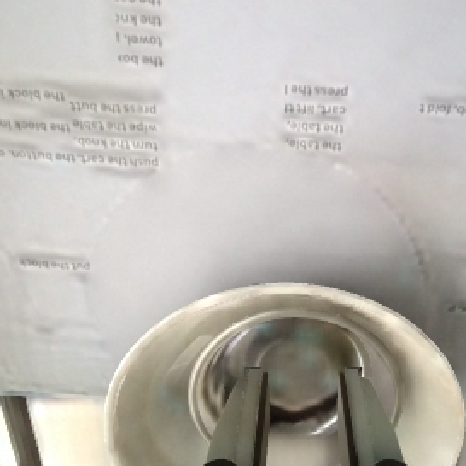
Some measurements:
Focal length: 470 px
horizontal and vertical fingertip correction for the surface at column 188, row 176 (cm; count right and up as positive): (-3.4, +6.0)
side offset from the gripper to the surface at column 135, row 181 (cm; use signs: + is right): -5.0
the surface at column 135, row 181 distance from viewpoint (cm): 13.8
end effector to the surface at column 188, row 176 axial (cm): 2.2
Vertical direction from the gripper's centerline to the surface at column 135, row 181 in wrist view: up
